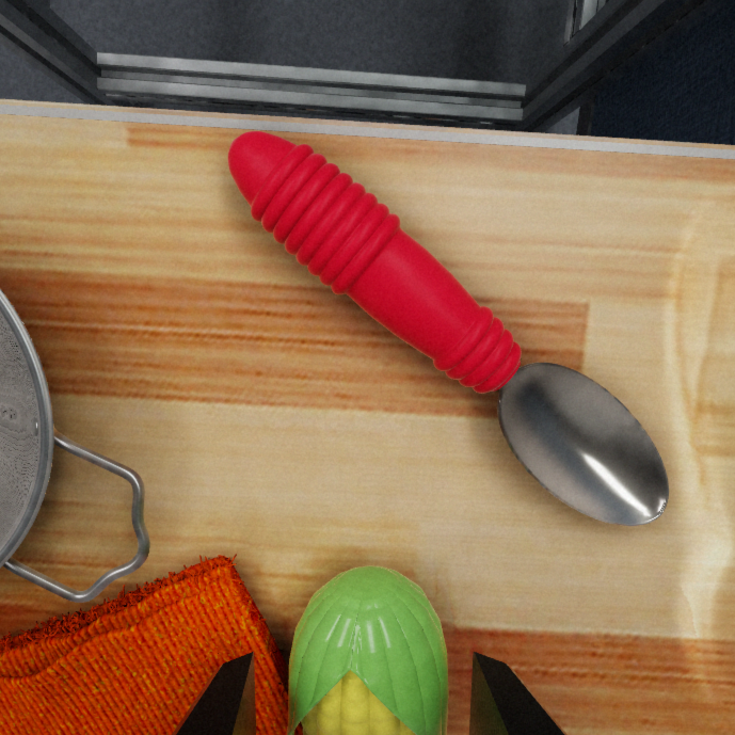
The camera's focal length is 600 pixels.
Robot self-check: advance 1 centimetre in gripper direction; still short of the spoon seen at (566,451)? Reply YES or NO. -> YES
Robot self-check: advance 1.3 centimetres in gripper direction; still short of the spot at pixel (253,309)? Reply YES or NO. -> YES
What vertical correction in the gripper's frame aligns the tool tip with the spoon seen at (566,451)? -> 6 centimetres up
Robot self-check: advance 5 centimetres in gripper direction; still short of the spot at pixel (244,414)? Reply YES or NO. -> NO
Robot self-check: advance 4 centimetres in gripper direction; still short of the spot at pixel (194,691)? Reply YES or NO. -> NO
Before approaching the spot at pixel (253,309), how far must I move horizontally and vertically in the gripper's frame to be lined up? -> 3 centimetres to the left; 10 centimetres up
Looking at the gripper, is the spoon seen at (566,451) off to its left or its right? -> right
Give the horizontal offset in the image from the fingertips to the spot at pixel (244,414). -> 3 centimetres to the left
